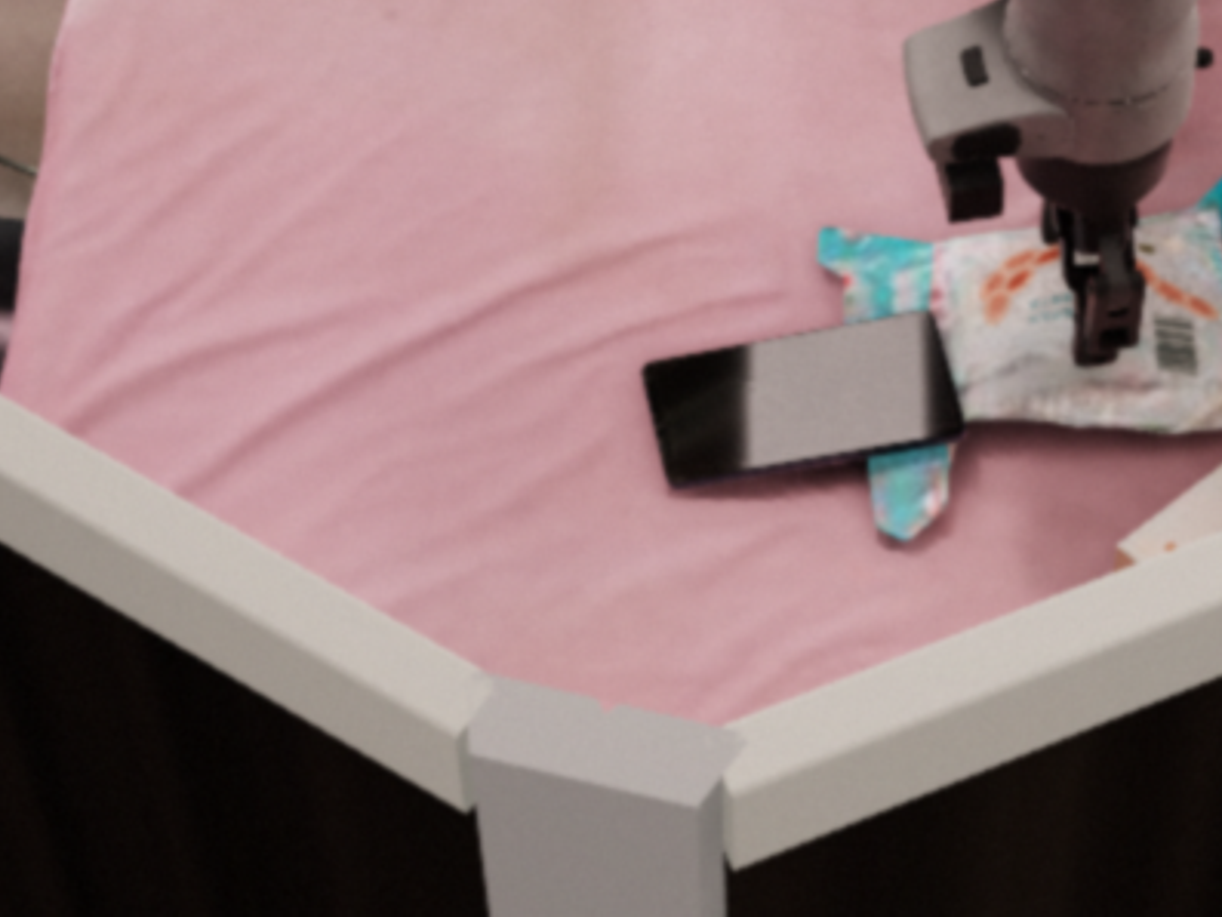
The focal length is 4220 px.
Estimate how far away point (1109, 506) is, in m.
2.050
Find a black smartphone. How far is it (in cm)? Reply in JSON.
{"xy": [844, 370], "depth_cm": 206.6}
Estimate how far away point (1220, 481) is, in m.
2.013
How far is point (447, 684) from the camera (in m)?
0.824
